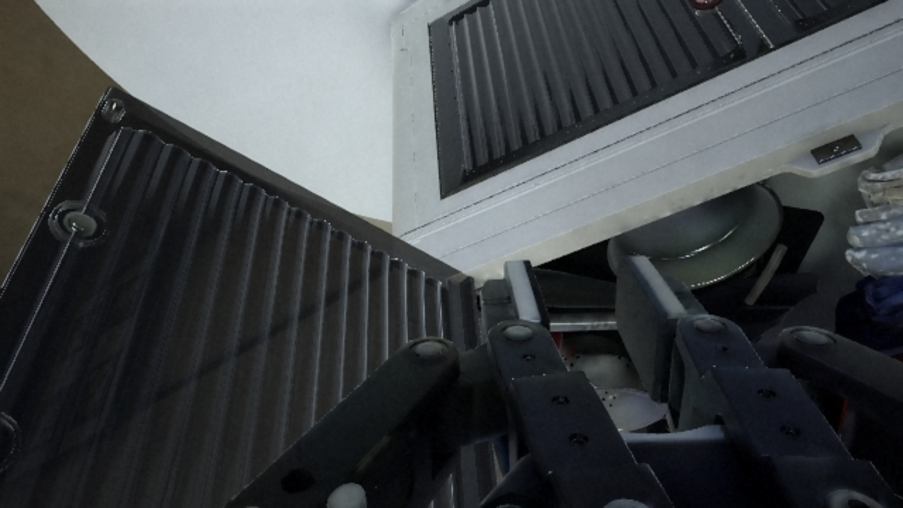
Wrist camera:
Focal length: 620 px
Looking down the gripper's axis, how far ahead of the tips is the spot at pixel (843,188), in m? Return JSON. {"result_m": 0.190}
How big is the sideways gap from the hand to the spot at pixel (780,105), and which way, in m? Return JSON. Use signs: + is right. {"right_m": 0.127}
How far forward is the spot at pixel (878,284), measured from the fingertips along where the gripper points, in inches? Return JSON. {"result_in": 5.0}
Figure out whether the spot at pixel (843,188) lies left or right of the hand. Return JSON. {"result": "right"}
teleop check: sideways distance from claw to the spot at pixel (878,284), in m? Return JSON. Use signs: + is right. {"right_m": 0.184}
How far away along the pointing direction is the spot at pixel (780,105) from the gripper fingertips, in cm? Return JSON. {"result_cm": 14.4}
